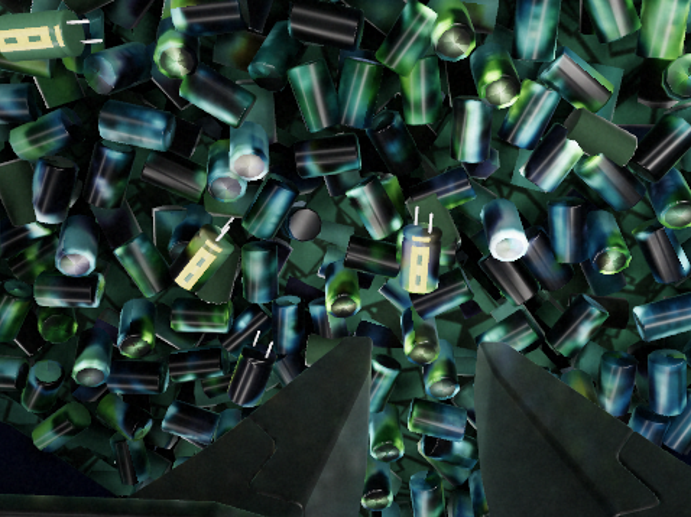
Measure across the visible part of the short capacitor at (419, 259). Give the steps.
True size: about 1.5 cm
Edge pixels: (418, 293), (422, 222)
Apparent size = sqrt((422 - 418)^2 + (293 - 222)^2) = 71 px
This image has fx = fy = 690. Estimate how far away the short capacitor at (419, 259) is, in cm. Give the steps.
Depth = focal length * true size / apparent size = 690 * 1.5 / 71 = 14.6 cm
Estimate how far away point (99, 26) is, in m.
0.136
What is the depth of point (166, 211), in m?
0.159
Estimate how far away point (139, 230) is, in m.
0.164
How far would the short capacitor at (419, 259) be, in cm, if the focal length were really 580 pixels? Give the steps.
Depth = focal length * true size / apparent size = 580 * 1.5 / 71 = 12.3 cm
